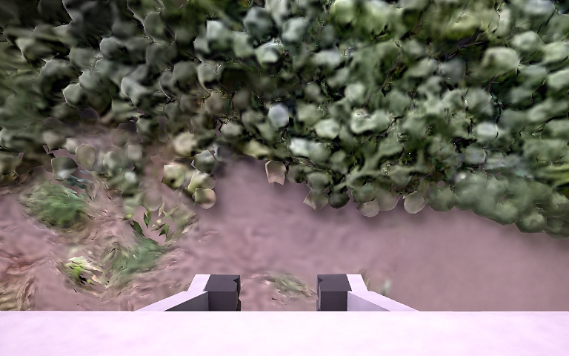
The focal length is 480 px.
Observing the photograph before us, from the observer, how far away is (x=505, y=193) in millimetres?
273

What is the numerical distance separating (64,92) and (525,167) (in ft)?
0.811

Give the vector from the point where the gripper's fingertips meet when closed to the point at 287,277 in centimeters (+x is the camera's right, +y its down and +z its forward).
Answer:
(0.4, 1.8, 11.6)

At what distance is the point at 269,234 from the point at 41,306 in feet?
0.460

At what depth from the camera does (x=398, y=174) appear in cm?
25.3

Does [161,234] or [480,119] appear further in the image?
[161,234]

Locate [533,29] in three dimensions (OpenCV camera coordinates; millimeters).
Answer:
(119, -71, 232)

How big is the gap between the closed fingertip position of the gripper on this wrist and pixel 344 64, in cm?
11.6

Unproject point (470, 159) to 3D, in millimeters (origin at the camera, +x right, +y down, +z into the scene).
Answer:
(100, -10, 260)

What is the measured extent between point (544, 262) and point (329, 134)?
0.153 metres

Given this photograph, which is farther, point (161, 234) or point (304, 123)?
point (161, 234)

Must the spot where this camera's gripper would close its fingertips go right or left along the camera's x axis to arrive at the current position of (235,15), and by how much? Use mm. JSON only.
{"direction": "left", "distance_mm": 20}

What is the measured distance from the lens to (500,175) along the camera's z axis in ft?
0.896

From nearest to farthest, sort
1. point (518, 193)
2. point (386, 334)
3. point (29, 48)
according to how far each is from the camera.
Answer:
point (386, 334) < point (29, 48) < point (518, 193)

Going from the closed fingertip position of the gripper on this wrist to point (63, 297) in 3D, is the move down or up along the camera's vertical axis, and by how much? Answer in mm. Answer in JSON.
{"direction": "down", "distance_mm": 30}

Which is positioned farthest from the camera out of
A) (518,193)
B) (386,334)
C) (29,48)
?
(518,193)

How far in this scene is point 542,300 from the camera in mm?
284

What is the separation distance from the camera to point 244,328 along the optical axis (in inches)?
4.04

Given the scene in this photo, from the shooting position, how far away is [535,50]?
23.3 cm

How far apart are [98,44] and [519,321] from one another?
0.232 meters

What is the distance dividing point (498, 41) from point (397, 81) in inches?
1.98

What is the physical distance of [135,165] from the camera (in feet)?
0.883

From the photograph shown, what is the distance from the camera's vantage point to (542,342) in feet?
0.318

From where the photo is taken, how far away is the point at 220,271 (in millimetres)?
280

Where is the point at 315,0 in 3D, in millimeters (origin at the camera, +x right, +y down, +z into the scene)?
(14, -76, 207)

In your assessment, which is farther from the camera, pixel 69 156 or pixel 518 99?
pixel 69 156

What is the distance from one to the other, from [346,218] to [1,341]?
0.202m
